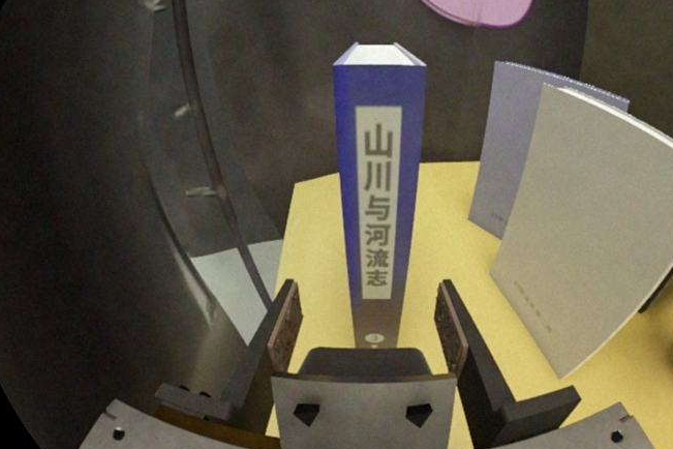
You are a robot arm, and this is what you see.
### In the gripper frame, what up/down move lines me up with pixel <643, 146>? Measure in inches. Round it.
It's 3 in up.

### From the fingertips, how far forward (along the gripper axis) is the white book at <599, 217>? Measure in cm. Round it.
I'd say 5 cm.

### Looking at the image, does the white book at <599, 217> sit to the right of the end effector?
yes

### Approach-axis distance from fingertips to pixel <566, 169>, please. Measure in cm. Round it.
Around 9 cm forward.

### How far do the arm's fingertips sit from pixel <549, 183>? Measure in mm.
Around 200 mm to pixel <549, 183>.

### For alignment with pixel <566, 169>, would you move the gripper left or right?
My answer: right.

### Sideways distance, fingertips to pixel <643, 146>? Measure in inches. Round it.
Just about 7 in right.

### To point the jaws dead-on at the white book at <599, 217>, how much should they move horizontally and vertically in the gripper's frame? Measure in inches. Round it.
You'd move 7 in right and 1 in up.

